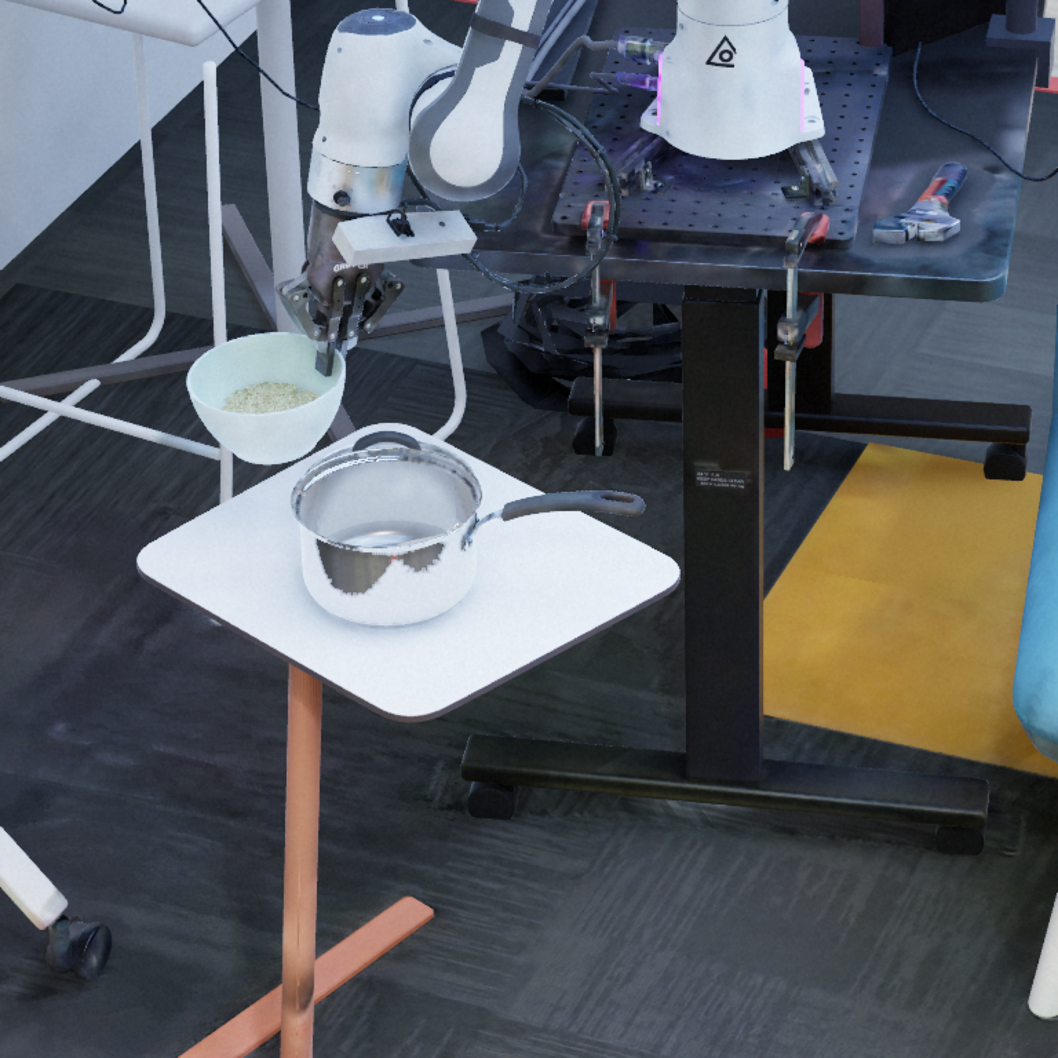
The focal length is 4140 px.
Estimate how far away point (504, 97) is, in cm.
369.2
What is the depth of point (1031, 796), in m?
4.588
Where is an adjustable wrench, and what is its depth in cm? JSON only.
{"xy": [927, 216], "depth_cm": 411.2}
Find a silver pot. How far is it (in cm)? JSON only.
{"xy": [354, 513], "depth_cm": 387.7}
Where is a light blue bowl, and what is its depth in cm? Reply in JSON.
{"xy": [269, 364], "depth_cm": 395.6}
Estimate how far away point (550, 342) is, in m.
5.323
